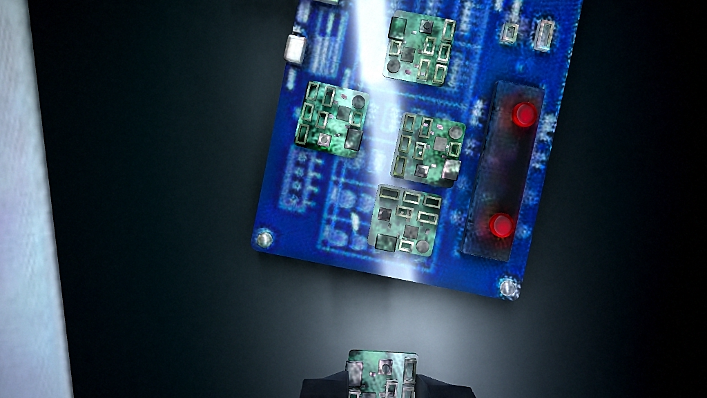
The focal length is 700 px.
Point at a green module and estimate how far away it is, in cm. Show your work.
Location: (395, 222)
Edge pixels: (372, 214), (436, 227)
Apparent size = √((436 - 372)² + (227 - 214)²) = 65 px
True size ≈ 2.4 cm
Depth = focal length · true size / apparent size = 700 · 2.4 / 65 = 25.8 cm
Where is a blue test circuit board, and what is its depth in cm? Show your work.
Location: (518, 74)
Edge pixels: (279, 97), (550, 151)
Apparent size = √((550 - 279)² + (151 - 97)²) = 276 px
True size ≈ 10.1 cm
Depth = focal length · true size / apparent size = 700 · 10.1 / 276 = 25.6 cm
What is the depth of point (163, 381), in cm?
28.1
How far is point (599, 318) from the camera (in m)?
0.28
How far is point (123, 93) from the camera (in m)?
0.28
